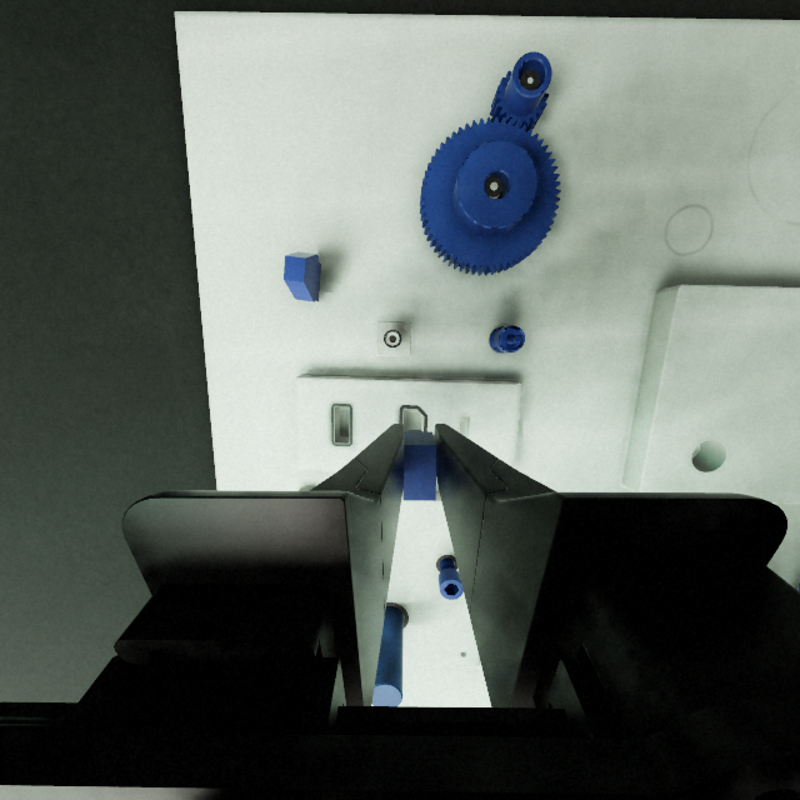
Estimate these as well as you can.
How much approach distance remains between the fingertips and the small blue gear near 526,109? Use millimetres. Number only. 62
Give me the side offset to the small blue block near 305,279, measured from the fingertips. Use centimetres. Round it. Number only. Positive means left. 5
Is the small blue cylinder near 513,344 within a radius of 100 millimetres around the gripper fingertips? yes
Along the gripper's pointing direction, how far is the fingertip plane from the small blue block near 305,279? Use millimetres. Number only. 39
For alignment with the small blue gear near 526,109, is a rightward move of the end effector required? yes
